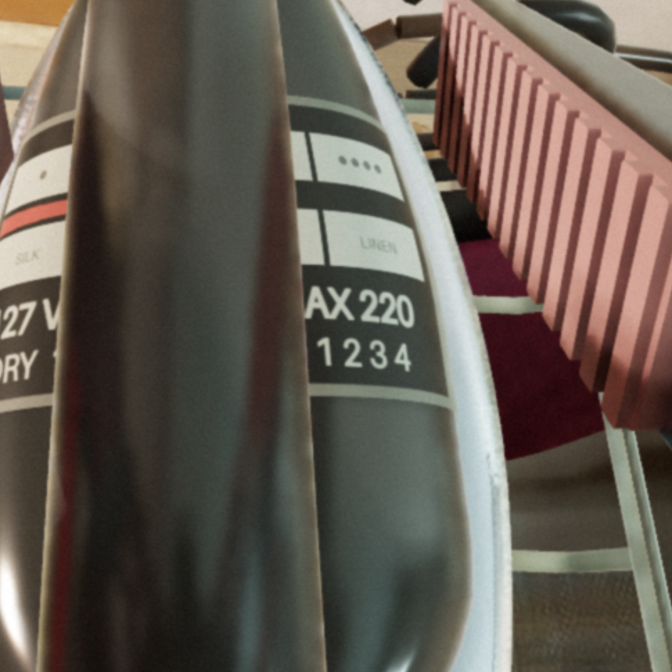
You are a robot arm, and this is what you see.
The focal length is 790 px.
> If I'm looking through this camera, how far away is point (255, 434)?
0.069 metres
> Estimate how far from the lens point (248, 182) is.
0.077 metres
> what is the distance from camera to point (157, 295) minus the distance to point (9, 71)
-1.131 metres
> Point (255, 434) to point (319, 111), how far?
0.089 metres
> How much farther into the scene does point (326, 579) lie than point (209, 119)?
0.039 metres
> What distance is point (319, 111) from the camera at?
0.143 metres
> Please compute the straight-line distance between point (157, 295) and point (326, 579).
0.060 metres
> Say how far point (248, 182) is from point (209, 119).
0.008 metres
